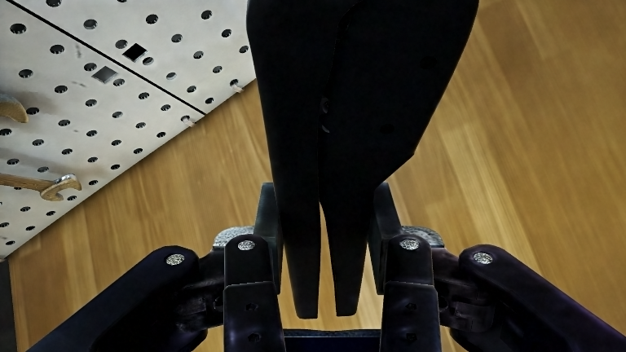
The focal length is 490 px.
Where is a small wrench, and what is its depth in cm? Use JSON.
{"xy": [43, 185], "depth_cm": 35.8}
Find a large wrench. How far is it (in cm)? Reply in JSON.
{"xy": [6, 109], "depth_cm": 28.6}
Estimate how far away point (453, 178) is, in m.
0.337
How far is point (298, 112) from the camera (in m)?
0.119
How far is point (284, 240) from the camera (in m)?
0.173
